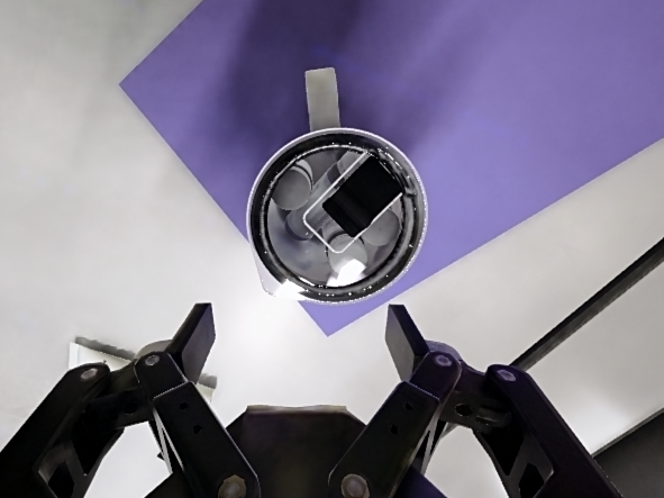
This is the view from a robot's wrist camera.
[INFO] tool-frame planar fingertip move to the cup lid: 0 inches right / 2 inches up
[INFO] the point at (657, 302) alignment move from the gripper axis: 13 inches right / 2 inches down
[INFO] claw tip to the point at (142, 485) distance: 15 inches
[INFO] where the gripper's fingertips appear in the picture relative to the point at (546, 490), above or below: above
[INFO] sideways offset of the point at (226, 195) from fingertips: 2 inches left
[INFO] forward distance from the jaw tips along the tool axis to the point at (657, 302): 4 inches
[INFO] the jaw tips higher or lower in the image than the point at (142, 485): higher
